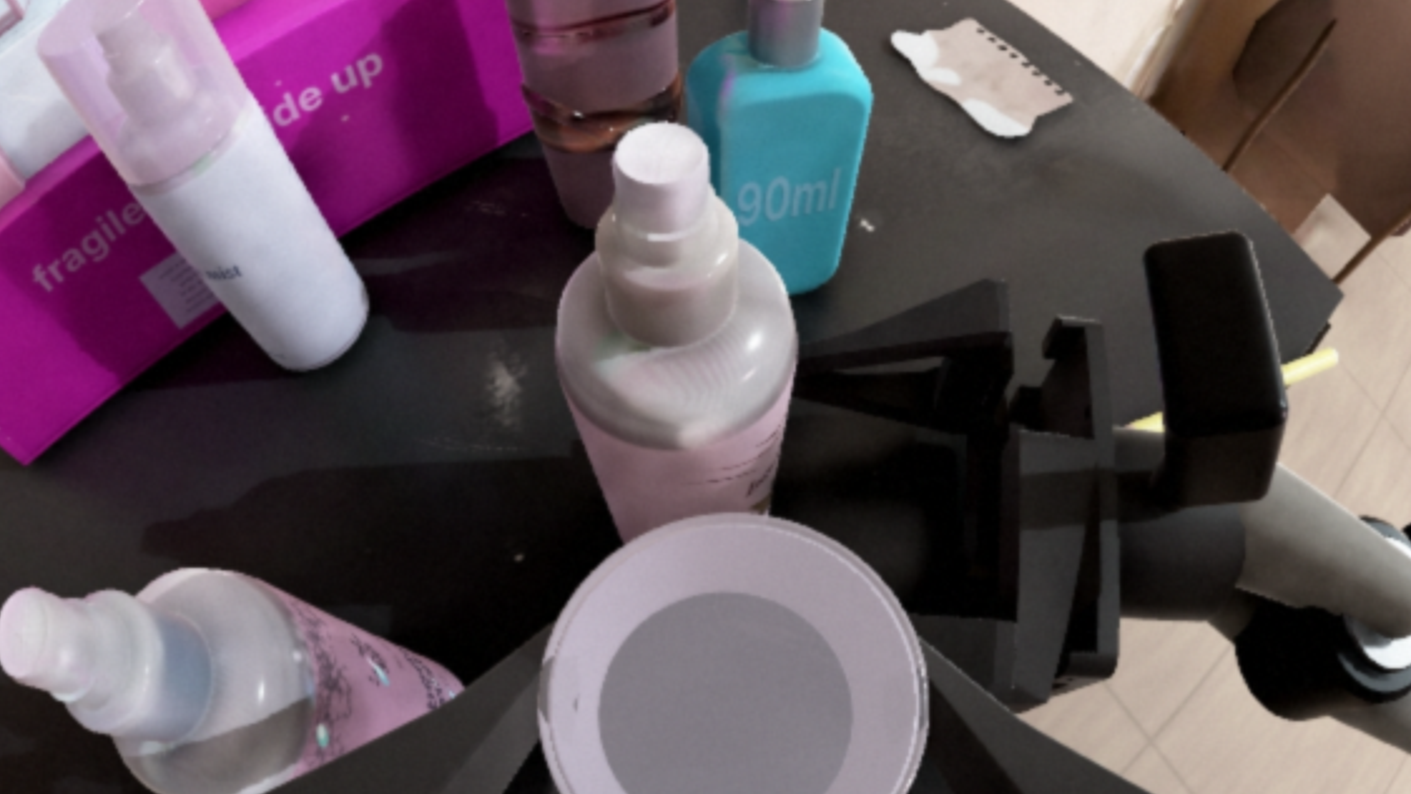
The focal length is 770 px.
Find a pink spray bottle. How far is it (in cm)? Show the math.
Position in the image: (716, 378)
Edge pixels: (555, 351), (787, 301)
Apparent size = sqrt((787 - 555)^2 + (351 - 301)^2) = 237 px
True size ≈ 4.7 cm
Distance = focal length * true size / apparent size = 770 * 4.7 / 237 = 15.3 cm
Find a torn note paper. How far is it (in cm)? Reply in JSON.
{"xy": [970, 74], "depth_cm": 37.2}
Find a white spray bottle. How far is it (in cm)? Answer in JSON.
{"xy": [209, 219], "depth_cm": 20.1}
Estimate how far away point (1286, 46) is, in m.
1.104
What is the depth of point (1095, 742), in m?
0.963
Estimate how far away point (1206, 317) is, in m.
0.118
